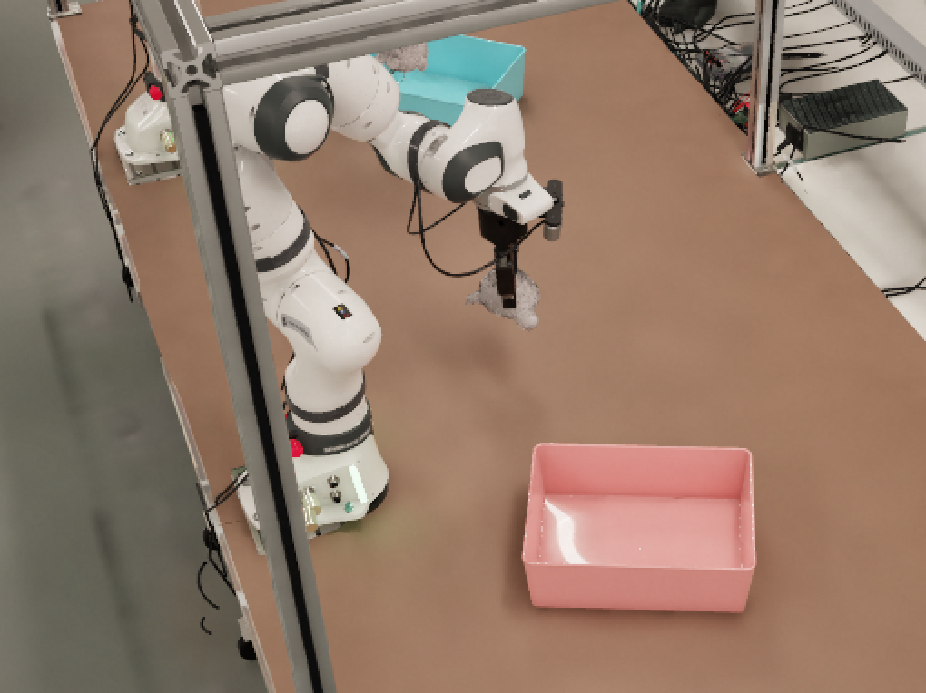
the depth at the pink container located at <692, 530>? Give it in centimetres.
It's about 243 cm away.
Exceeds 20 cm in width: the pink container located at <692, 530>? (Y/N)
Y.
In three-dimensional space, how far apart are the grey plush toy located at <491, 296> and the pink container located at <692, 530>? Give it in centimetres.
Estimated: 50 cm.
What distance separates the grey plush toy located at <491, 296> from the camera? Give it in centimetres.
258 cm from the camera.
